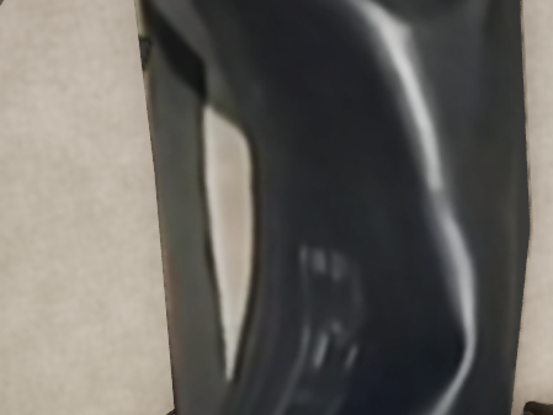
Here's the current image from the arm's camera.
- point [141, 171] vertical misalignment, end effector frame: up 7.0 cm
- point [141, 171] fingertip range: 9.6 cm
